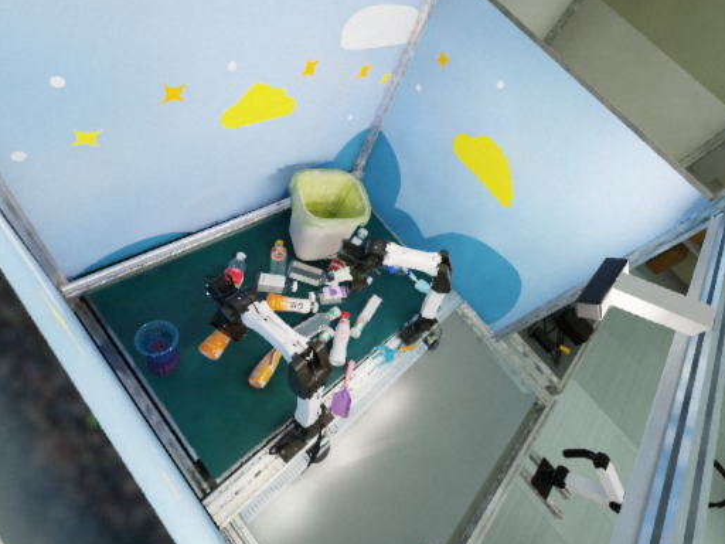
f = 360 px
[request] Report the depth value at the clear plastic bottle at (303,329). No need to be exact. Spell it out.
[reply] One hundred twenty-seven centimetres
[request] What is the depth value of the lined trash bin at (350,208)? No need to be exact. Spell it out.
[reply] One hundred forty-three centimetres
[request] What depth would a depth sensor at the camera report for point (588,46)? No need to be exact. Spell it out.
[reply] One hundred ninety-five centimetres
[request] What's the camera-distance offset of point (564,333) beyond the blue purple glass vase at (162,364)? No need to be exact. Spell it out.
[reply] Seventy-seven centimetres
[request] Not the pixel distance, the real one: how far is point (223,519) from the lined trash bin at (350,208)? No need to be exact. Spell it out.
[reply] One hundred seven centimetres
